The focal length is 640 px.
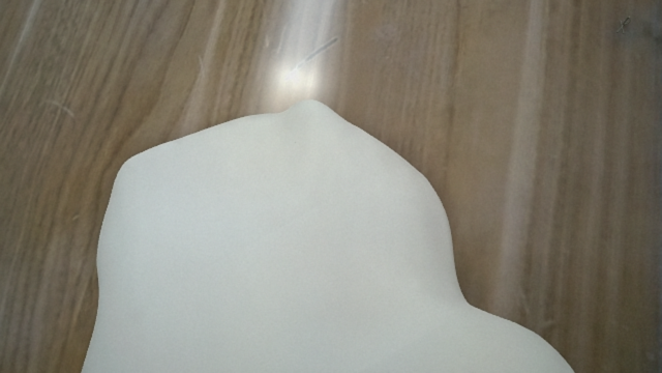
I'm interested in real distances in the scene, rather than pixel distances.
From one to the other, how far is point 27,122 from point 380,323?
22.1cm

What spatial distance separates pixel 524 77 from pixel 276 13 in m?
0.143

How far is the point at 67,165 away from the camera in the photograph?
0.338 metres

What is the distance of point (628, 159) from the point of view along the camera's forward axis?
33.1 cm

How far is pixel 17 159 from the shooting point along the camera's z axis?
0.340 meters

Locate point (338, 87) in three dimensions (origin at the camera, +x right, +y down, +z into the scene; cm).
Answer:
(0.4, -5.4, 34.8)

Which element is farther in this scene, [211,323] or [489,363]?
[211,323]

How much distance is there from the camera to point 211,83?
0.351 m

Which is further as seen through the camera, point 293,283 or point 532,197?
point 532,197

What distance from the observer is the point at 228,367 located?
0.274 m

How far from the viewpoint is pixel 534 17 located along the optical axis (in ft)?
1.174

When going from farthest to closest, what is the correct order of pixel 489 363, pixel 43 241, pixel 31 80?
1. pixel 31 80
2. pixel 43 241
3. pixel 489 363

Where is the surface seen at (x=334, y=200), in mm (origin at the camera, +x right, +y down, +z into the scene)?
(2, 6, 294)

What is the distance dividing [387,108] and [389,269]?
101 millimetres

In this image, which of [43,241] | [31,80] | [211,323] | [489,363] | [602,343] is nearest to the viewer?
[489,363]

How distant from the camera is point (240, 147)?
1.055 ft

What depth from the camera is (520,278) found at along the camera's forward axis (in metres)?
0.314

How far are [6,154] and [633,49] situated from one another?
1.134ft

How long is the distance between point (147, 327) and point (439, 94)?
7.49 inches

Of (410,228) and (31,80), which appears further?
(31,80)

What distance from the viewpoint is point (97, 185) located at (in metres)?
0.334

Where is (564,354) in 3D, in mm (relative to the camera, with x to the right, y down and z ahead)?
(111, 80, 302)

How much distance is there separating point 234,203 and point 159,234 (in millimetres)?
38
